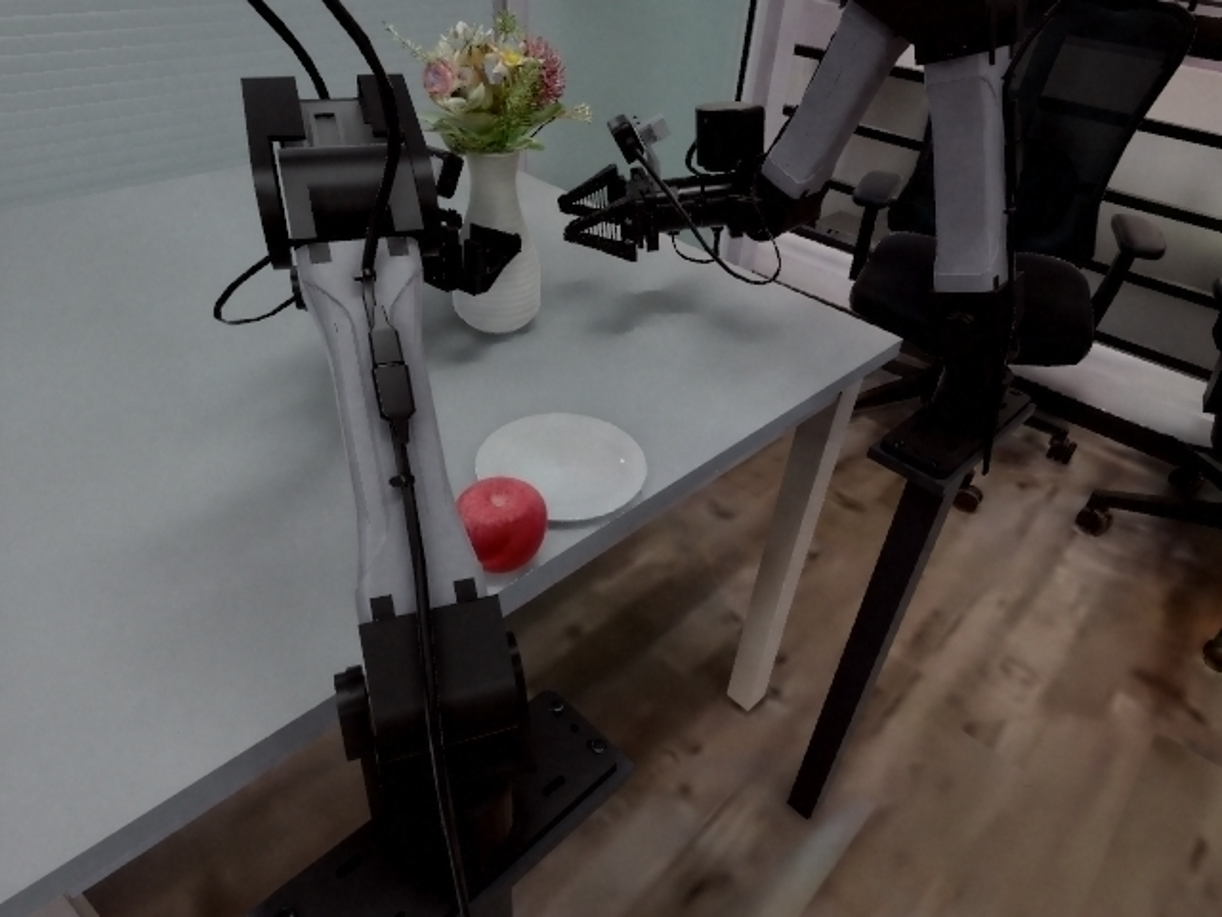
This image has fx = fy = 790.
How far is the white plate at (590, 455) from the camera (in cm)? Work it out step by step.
Actual size ≈ 15.5 cm
Opposite edges: (475, 467), (647, 467)
Apparent size = 647 − 475 = 172 px
Depth = focal length × actual size / apparent size = 790 × 15.5 / 172 = 71.2 cm
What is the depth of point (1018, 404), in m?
0.831
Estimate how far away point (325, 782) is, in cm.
124.9
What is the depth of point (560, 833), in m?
0.456
